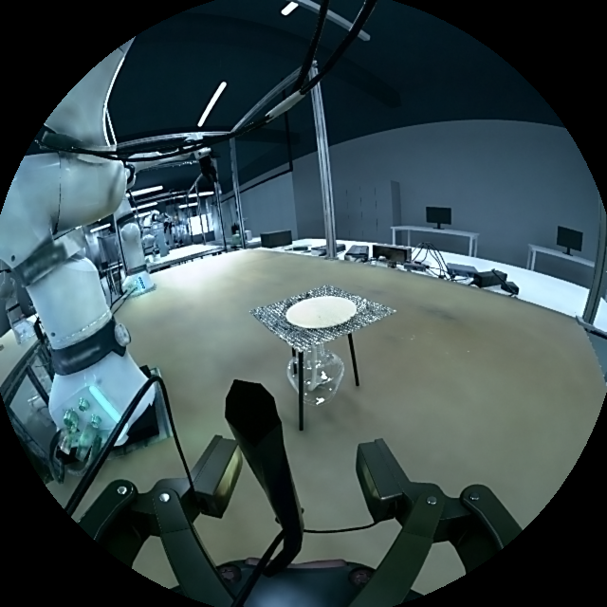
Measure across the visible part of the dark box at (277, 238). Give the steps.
Actual span ≈ 30.7 cm
Opposite edges: (260, 241), (291, 236)
Span in the image = √((291 − 260)² + (241 − 236)²) = 31 px
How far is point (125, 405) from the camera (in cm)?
20.3
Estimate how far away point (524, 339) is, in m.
0.307
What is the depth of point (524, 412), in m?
0.167
